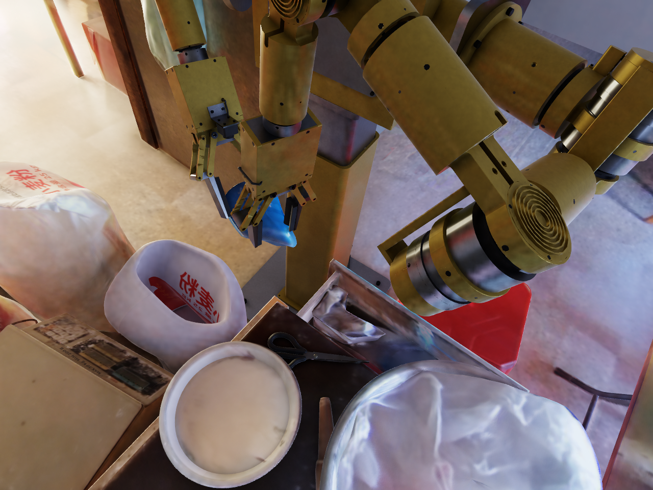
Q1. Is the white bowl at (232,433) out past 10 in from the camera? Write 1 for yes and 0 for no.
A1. 1

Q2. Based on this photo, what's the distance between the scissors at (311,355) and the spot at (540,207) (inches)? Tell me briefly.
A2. Roughly 19.5 in in a straight line.

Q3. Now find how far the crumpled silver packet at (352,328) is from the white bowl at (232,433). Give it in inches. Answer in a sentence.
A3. It's about 12.8 in.

